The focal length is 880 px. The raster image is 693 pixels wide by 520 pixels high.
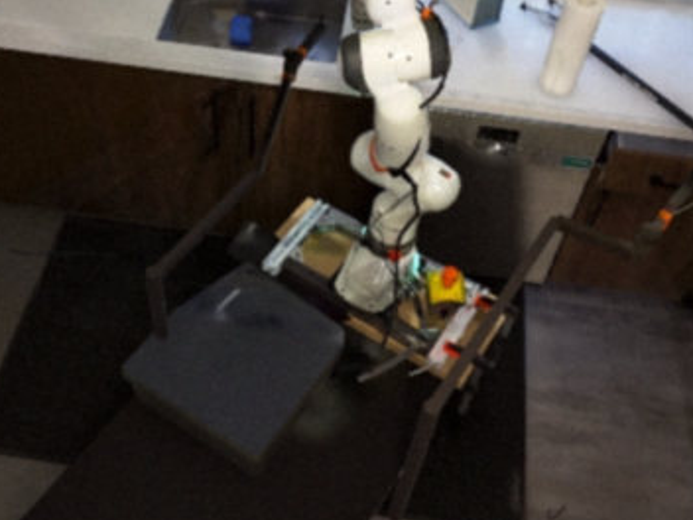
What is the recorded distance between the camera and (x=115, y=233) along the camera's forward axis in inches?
124.50

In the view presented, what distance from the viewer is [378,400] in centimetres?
204.6

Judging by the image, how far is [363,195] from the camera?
2.852 metres

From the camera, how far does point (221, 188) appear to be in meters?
2.906

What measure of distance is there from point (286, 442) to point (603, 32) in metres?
1.611

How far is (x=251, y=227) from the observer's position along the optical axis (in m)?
2.292

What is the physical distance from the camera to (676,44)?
2.699 metres

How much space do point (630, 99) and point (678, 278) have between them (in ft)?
2.465

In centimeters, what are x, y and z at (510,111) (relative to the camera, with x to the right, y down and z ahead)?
(45.9, -41.6, 248.2)

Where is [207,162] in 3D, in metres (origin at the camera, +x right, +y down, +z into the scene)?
(-0.448, -0.314, 2.817)

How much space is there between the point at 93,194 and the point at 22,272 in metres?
0.374

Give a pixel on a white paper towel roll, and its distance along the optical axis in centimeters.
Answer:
(575, 40), 235.8 centimeters

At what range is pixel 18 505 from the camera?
252.3 centimetres

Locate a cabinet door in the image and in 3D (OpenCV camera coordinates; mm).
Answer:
[174,121], at (-532, -428, 2690)

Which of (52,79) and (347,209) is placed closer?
(52,79)

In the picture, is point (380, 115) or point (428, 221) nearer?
point (380, 115)

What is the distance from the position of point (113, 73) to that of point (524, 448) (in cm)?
169.8

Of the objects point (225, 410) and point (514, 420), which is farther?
point (514, 420)

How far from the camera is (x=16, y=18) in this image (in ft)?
8.309
